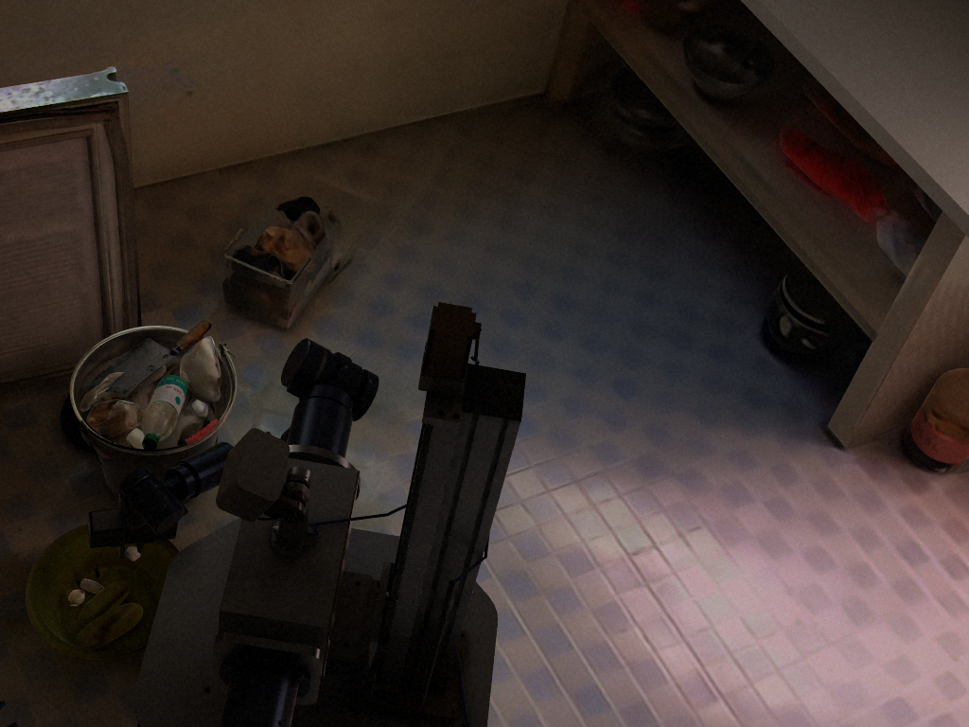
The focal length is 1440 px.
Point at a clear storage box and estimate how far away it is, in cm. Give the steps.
Pixel: (261, 293)
Edge pixels: (251, 319), (301, 202)
Size in the image = sqrt((301 - 251)**2 + (319 - 202)**2) = 127 px
True size ~ 30.9 cm
Distance = focal length * true size / size in the image = 1440 * 30.9 / 127 = 350.4 cm
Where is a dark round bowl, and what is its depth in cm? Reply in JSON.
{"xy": [726, 70], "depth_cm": 378.2}
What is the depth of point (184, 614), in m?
2.503
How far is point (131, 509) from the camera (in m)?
2.616
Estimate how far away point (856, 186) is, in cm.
337.5
